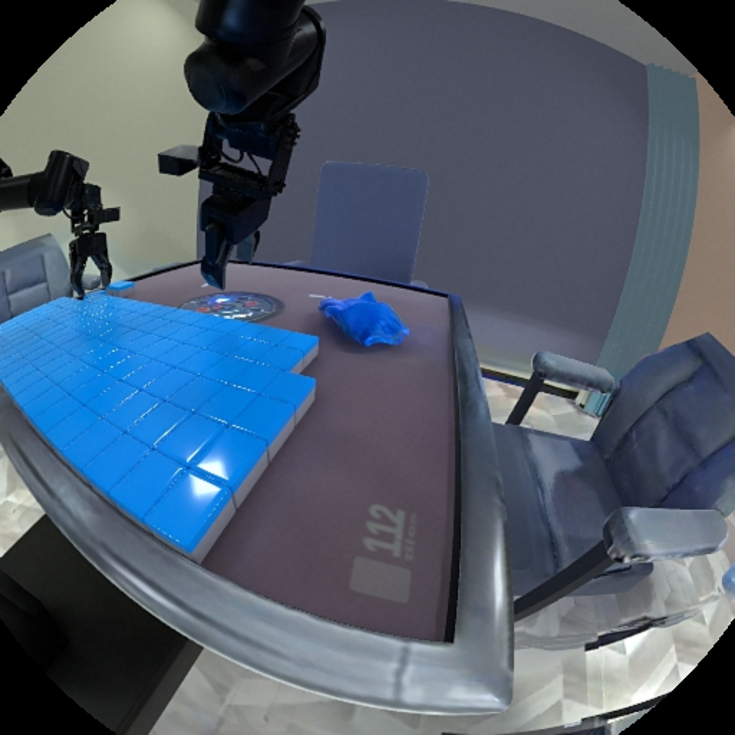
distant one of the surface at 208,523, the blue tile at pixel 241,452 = the blue tile at pixel 241,452
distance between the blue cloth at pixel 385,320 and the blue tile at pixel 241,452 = 30.7 cm
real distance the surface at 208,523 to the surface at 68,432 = 16.1 cm
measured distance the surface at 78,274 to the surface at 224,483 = 64.7 cm
